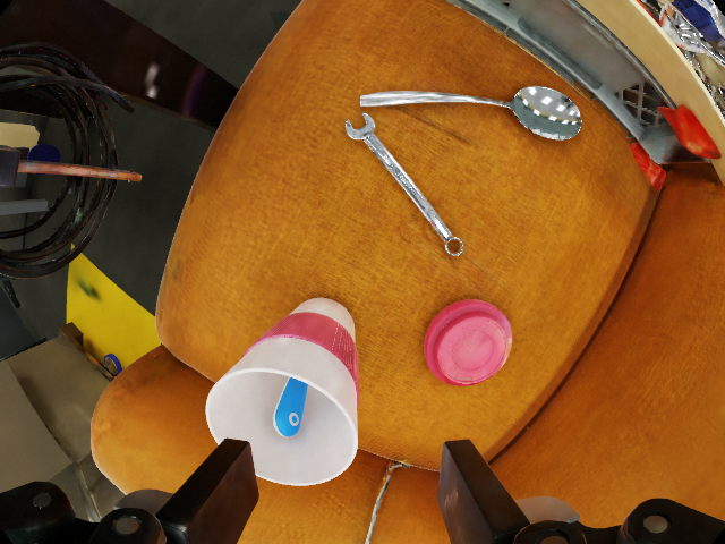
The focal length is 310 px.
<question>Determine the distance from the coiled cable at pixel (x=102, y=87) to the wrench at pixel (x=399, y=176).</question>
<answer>Straight line: 275 mm.</answer>
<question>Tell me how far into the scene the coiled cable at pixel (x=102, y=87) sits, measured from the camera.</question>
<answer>Looks like 144 mm.</answer>
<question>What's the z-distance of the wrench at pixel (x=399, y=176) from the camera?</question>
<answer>277 mm from the camera.</answer>
